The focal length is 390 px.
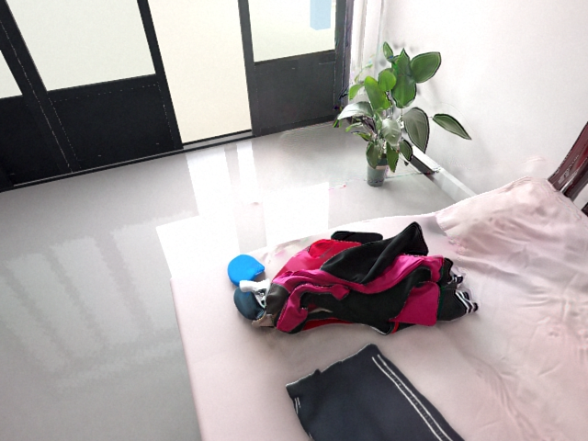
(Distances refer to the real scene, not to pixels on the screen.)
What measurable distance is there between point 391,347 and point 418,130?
1.306m

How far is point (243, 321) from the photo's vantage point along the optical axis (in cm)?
114.2

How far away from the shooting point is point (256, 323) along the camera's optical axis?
1106 millimetres

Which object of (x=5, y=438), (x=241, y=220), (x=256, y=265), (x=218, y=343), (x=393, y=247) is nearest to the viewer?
(x=218, y=343)

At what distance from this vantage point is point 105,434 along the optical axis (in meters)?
1.403

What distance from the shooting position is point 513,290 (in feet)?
4.018

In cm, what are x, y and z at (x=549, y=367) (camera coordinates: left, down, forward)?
(-68.0, 39.2, 103.8)

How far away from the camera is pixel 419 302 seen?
110.4 centimetres

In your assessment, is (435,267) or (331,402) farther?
(435,267)

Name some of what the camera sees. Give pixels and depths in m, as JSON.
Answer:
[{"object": "potted rubber plant", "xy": [390, 129], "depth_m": 1.980}]

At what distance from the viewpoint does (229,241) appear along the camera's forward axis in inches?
84.79

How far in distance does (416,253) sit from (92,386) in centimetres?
134.2

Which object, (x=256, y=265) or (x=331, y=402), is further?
(x=256, y=265)

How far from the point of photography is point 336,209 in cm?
234.0

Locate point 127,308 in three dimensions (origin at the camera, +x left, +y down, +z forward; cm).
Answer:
(78.0, 41.0, 182.6)

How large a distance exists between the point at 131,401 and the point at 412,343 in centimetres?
108.8

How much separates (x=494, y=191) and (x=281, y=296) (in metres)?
0.973

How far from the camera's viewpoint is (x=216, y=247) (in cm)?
211.8
